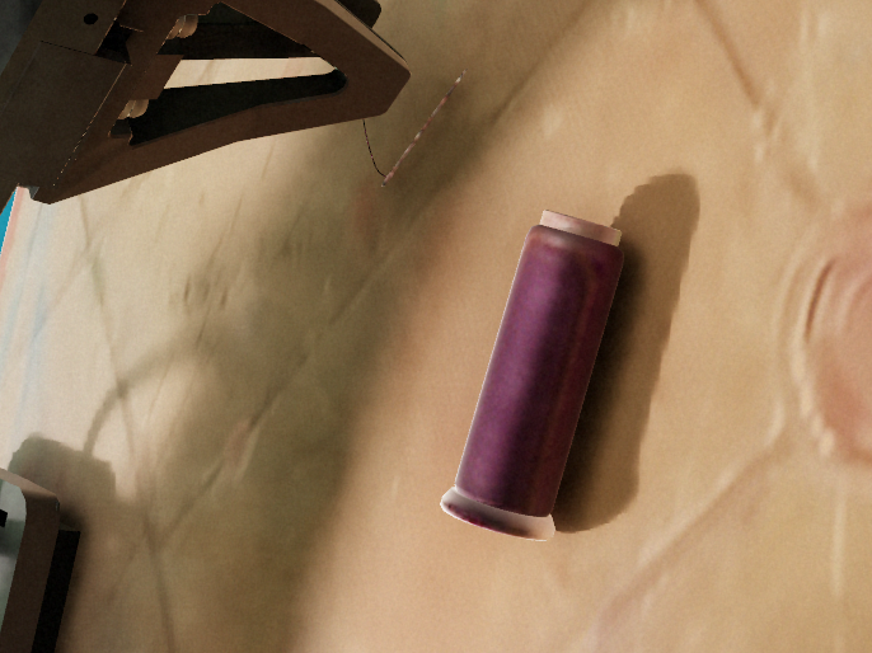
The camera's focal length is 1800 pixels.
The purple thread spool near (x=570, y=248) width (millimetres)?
Around 20 mm
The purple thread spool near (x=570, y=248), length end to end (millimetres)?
Around 61 mm
